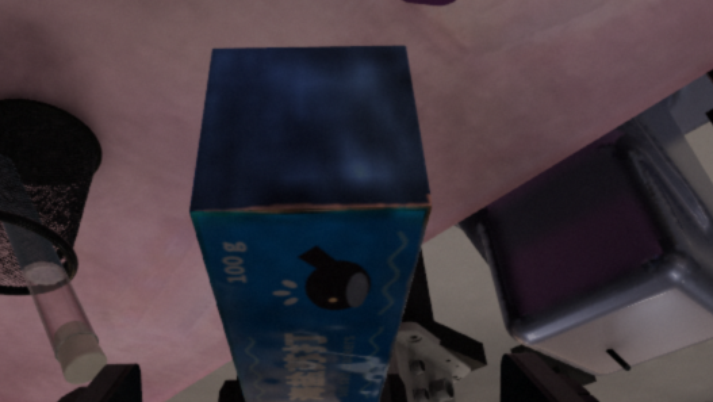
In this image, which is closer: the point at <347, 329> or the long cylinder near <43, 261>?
The point at <347, 329> is in front.

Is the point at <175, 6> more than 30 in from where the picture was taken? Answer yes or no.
No

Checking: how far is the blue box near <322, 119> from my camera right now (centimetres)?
Close to 13.4 cm.

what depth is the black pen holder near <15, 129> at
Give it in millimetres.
Roughly 350 mm.

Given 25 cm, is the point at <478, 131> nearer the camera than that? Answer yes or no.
No

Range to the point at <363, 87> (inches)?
Depth: 5.6 in.

